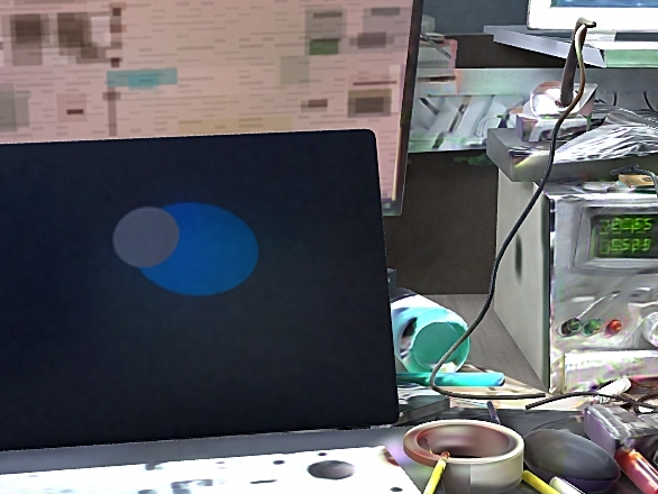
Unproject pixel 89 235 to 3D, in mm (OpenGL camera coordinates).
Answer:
(-195, 10, -1246)

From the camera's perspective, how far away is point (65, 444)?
124.2cm

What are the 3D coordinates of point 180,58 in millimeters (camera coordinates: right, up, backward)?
(-146, 184, -1511)

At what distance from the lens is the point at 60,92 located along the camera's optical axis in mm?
1500

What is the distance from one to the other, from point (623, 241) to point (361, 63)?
1.096ft

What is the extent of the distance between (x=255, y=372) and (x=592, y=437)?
290 mm

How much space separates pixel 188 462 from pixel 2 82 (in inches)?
18.91

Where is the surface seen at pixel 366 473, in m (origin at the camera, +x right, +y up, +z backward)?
(0.029, -0.173, -1.179)

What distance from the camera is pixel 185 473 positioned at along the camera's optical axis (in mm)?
1180

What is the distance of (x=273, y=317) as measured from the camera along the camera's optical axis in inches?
49.88

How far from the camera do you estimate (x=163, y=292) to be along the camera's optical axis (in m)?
1.254

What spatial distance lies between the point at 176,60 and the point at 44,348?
0.388 meters

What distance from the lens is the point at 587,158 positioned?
138.1 cm

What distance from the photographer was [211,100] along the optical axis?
1.533m

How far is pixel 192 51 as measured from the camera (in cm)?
151.0

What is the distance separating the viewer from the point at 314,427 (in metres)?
1.271

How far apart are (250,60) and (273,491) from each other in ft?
1.735

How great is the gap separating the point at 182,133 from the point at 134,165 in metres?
0.293
